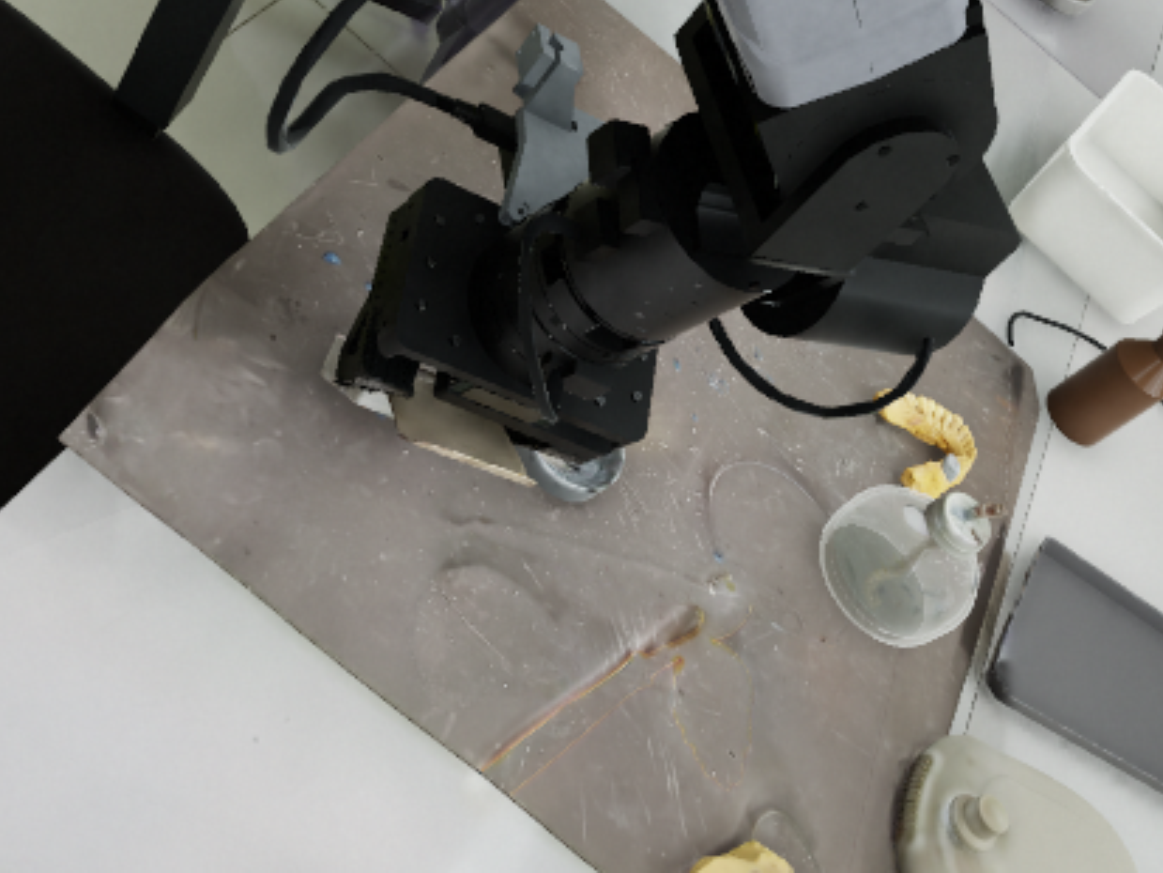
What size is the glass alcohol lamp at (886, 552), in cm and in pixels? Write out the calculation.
True size ≈ 7.2 cm
Edge pixels: (848, 501), (947, 633)
Size in the image = √((947 - 848)² + (633 - 501)²) = 165 px
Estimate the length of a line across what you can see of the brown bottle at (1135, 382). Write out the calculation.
True size ≈ 3.8 cm
Edge pixels: (1110, 346), (1151, 405)
Size in the image = √((1151 - 1110)² + (405 - 346)²) = 72 px
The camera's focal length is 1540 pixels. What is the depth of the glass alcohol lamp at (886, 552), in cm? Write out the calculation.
Depth = focal length × true size / size in the image = 1540 × 7.2 / 165 = 67.2 cm
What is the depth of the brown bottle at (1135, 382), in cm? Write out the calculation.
Depth = focal length × true size / size in the image = 1540 × 3.8 / 72 = 81.3 cm
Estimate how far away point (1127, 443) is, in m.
0.909
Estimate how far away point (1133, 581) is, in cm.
83.3
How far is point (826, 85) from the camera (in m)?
0.365
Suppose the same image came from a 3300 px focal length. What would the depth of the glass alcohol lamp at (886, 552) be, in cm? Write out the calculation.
Depth = focal length × true size / size in the image = 3300 × 7.2 / 165 = 144.0 cm
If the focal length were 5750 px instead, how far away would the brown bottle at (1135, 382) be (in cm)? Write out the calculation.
Depth = focal length × true size / size in the image = 5750 × 3.8 / 72 = 303.5 cm
